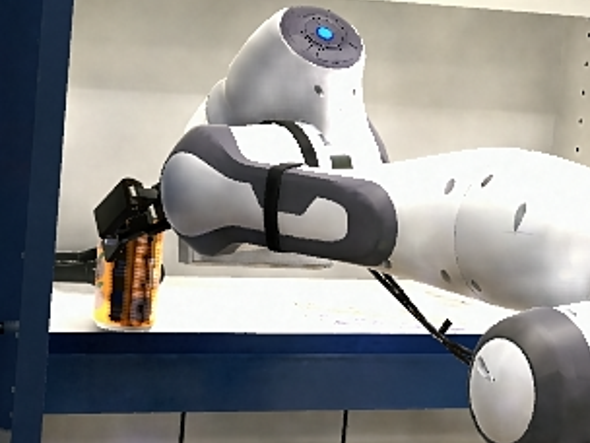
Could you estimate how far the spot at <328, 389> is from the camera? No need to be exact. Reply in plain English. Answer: The camera is 2.3 m from the spot at <328, 389>.
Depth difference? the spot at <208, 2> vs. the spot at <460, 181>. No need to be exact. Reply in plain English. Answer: About 0.9 m further away.
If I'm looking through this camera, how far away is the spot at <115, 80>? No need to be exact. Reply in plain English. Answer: The camera is 2.5 m from the spot at <115, 80>.
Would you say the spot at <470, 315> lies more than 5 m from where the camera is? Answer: nope
